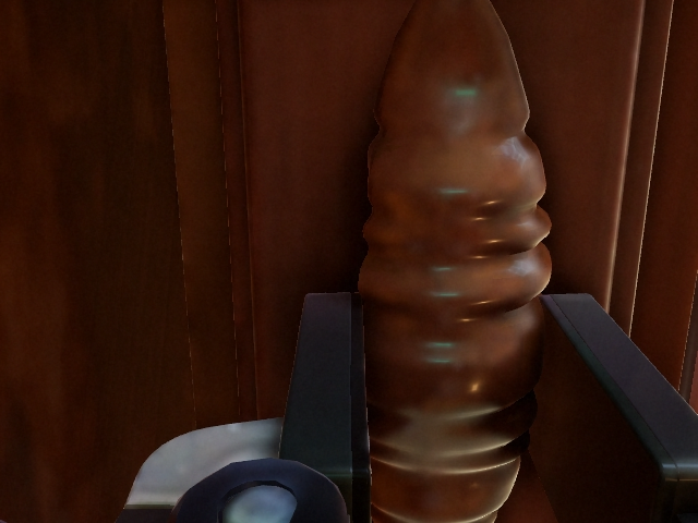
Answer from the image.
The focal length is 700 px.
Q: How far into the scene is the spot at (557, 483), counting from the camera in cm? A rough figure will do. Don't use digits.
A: eight centimetres
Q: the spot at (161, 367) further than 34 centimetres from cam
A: nope
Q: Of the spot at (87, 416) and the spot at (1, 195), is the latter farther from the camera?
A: nope
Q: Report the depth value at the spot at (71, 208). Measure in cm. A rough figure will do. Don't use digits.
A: ten centimetres
